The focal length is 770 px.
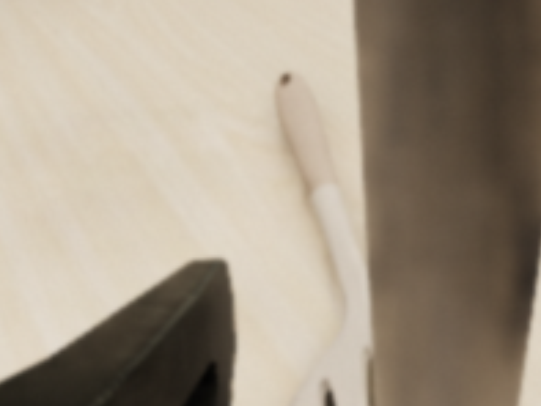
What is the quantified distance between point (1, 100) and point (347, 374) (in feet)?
1.055

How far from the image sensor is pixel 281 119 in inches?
17.36

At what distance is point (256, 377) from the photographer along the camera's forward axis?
31.3 centimetres

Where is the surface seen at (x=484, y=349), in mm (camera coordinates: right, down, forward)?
(24, 16, 83)

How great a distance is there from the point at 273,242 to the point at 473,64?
1.040 ft

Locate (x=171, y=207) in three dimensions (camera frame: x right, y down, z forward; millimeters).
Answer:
(-49, 3, 406)

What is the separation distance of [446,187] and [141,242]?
32.7 centimetres

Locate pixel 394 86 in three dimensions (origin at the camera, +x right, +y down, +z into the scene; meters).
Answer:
(0.011, -0.010, 0.066)

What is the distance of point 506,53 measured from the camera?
6.1cm

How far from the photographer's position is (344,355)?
0.969 ft

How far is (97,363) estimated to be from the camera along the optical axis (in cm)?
6.8

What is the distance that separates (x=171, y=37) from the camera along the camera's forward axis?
0.556 m

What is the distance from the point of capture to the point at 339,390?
0.912 ft

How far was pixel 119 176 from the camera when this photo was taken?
431mm

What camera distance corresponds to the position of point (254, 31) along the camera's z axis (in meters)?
0.552
